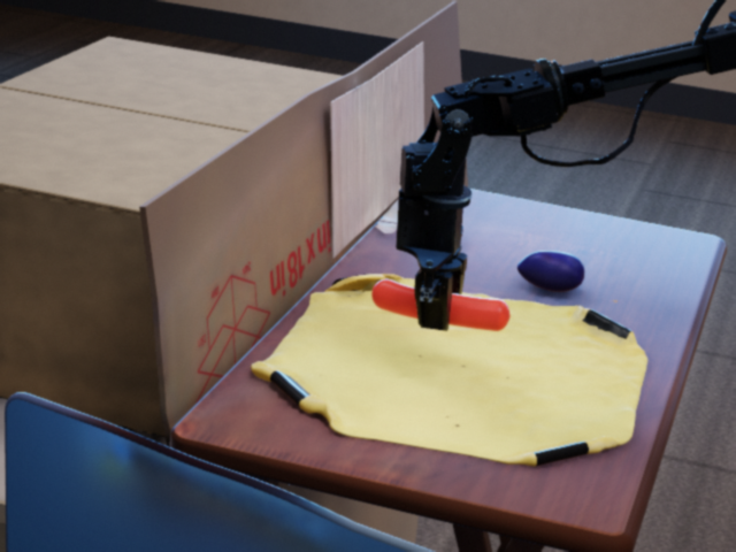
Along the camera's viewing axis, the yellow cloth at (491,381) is 1.24 metres out.
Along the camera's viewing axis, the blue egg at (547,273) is 1.41 metres out.
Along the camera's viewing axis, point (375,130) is 1.54 metres out.
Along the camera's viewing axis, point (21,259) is 1.33 metres out.
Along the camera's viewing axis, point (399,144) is 1.63 metres out.
